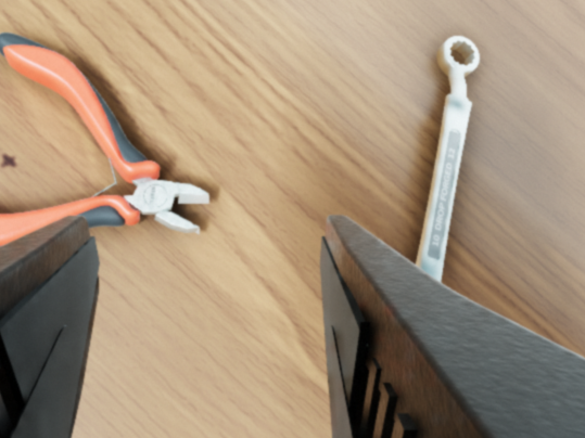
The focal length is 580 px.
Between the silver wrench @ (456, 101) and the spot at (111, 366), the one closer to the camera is the spot at (111, 366).
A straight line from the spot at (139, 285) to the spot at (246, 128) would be 82 millimetres long.
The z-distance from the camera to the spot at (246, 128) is 253 millimetres.
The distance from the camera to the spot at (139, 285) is 225 millimetres.
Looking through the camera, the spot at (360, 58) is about 277 millimetres away.
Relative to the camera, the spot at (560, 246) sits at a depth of 276 millimetres.
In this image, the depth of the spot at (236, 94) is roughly 256 millimetres.
